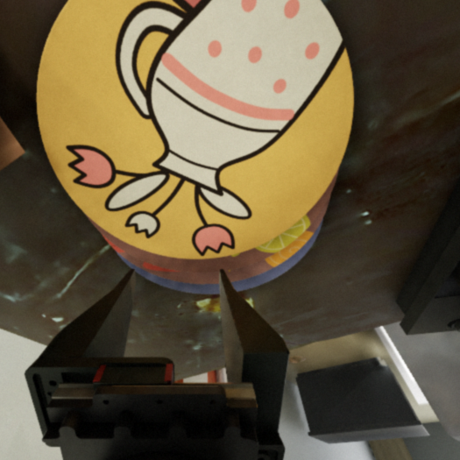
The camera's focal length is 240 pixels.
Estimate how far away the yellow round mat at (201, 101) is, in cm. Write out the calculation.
Physical size ≈ 14.7 cm
Edge pixels: (37, 101), (353, 101)
Apparent size = 353 - 37 = 316 px
Distance from the camera = focal length · physical size / apparent size = 240 · 14.7 / 316 = 11.2 cm
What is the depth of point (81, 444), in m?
0.088
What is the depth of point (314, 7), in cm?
8.9
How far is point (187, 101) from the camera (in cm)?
11.0
